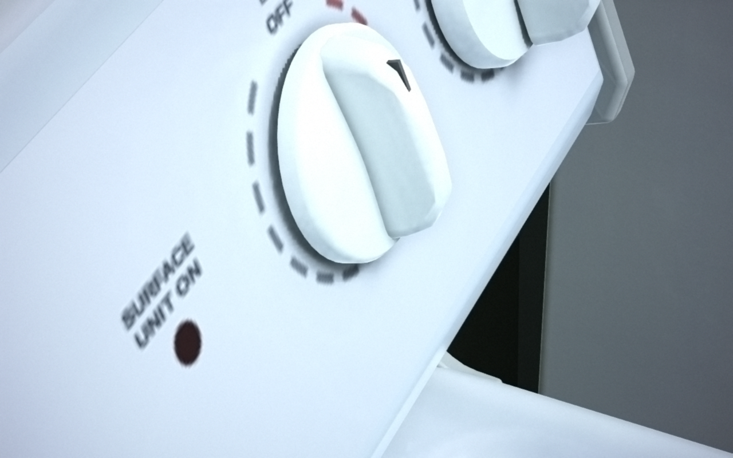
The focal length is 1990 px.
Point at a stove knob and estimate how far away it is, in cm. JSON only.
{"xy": [357, 173], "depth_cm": 39.0}
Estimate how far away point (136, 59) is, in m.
0.347
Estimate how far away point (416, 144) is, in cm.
38.5
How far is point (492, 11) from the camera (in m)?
0.439
